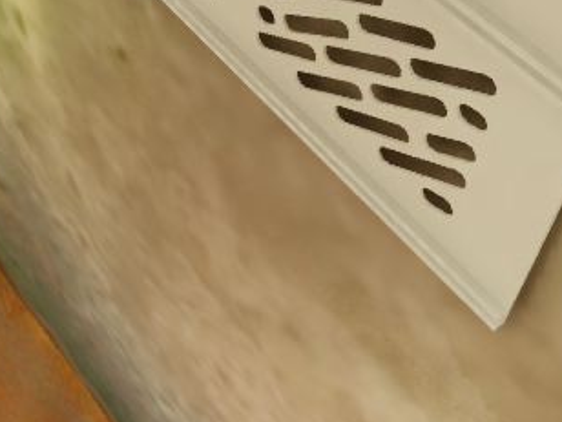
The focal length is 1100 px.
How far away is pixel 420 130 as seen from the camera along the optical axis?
11.63 inches

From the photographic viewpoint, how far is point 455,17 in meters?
0.257

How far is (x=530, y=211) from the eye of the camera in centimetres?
27.5

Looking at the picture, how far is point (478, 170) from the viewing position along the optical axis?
11.18 inches

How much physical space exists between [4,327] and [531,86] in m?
0.520

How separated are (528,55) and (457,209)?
0.065 m

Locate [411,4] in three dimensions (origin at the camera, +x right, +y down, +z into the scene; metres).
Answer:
(0.032, -0.051, 0.272)

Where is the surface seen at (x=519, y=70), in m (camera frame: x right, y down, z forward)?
(0.053, -0.031, 0.249)

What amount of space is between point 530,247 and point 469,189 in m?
0.022

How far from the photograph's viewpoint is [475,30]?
10.02 inches

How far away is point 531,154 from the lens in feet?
0.867

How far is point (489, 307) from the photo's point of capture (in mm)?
303

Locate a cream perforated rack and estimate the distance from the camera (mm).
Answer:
[531,33], 245 mm

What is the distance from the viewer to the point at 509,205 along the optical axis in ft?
0.920

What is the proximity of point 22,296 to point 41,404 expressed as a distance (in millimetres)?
81
